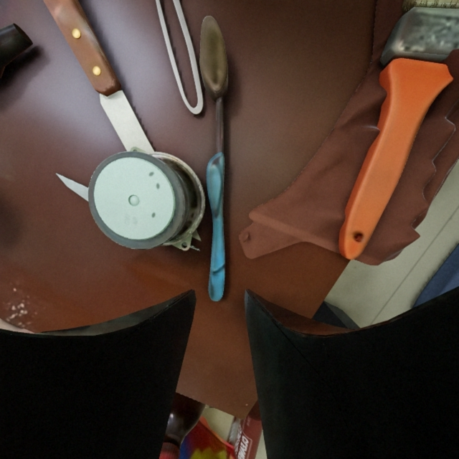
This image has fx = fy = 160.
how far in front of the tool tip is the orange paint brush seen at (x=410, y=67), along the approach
7.3 cm

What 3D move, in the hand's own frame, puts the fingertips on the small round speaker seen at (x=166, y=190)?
3.2 cm to the left, 5.9 cm up and 2.3 cm forward

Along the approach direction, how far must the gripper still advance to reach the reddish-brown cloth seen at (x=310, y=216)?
4.9 cm

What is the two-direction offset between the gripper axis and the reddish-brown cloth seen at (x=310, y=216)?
7.6 cm to the right and 2.9 cm up

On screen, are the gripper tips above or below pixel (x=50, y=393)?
above

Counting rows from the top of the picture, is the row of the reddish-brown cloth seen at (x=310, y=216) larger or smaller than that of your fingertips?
smaller

